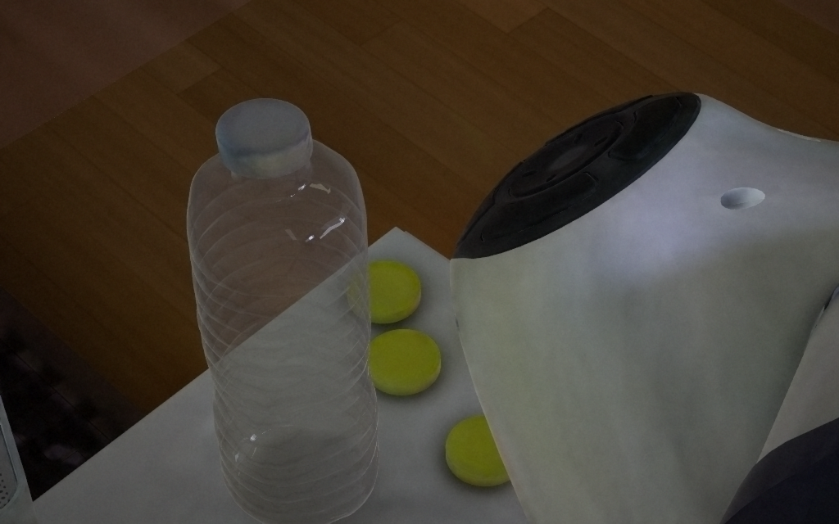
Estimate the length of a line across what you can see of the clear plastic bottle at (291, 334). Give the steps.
True size ≈ 6.2 cm
Opposite edges: (202, 345), (371, 325)
Size in pixels = √((371 − 202)² + (345 − 325)²) = 170 px
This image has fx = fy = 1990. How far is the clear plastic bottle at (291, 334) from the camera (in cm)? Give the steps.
Distance from the camera = focal length × true size ÷ size in pixels = 1990 × 6.2 ÷ 170 = 72.6 cm
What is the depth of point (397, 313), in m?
0.865
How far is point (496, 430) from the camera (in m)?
0.484
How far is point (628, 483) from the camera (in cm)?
46.1
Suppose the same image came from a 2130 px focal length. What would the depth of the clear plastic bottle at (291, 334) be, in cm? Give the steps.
Distance from the camera = focal length × true size ÷ size in pixels = 2130 × 6.2 ÷ 170 = 77.7 cm
